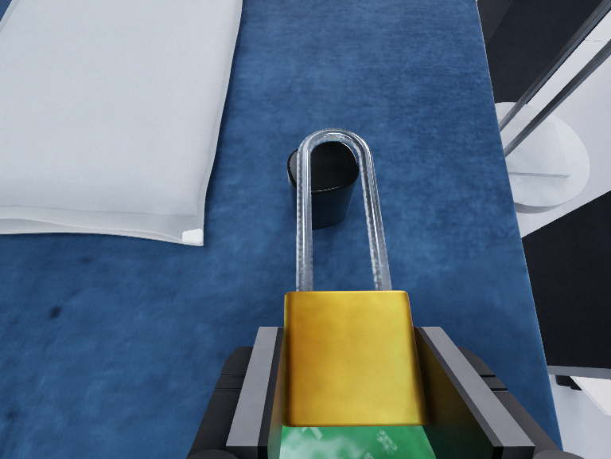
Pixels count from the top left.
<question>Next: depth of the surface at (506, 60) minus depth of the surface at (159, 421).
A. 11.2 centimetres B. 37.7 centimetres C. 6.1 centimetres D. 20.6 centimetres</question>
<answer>B.</answer>
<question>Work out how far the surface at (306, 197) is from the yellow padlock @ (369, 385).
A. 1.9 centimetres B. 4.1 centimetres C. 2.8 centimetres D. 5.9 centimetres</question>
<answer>D.</answer>
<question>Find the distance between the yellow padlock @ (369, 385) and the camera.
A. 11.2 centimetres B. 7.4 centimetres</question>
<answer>B.</answer>
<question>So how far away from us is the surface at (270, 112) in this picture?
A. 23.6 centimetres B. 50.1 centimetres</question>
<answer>A.</answer>
